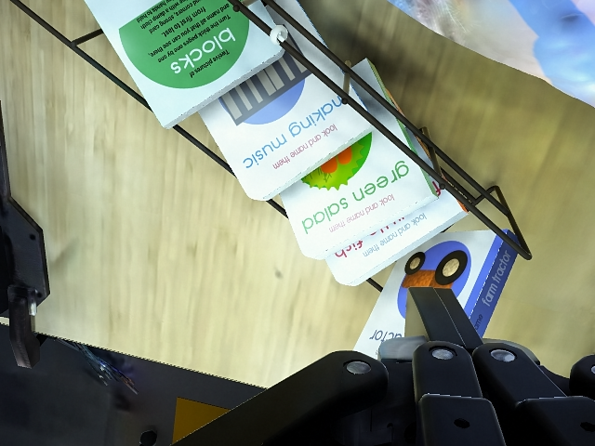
Where is the surface at (452, 23) left-right relative to the gripper fingers, and how far in meters? Answer in JSON. Positive means right.
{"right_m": 0.038}

how far from the fish booklet at pixel (397, 239) are the gripper tips right now
Measure in meters. Answer in JSON.
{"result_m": 0.189}

Are my fingertips within 0.1 metres of the dark wire basket at pixel (387, 133)? Answer in JSON.
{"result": false}

